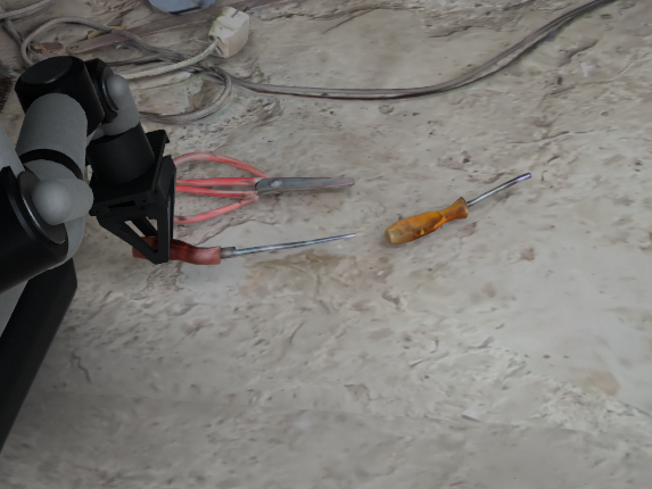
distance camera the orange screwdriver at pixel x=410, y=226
275 cm
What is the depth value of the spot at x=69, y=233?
232 cm
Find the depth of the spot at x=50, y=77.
251 cm
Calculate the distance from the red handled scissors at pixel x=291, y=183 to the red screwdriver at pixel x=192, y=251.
17 cm
